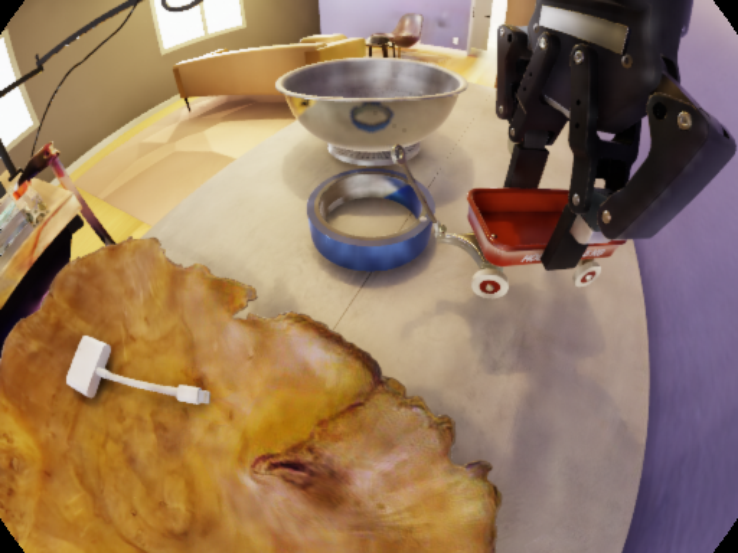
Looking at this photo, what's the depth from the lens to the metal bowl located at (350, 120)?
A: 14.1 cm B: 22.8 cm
B
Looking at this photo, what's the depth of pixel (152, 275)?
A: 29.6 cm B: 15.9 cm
B
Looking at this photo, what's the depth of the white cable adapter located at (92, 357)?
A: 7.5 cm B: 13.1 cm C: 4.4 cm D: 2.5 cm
B
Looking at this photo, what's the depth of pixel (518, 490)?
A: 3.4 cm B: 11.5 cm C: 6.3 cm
B
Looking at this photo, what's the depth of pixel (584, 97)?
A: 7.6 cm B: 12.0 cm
A
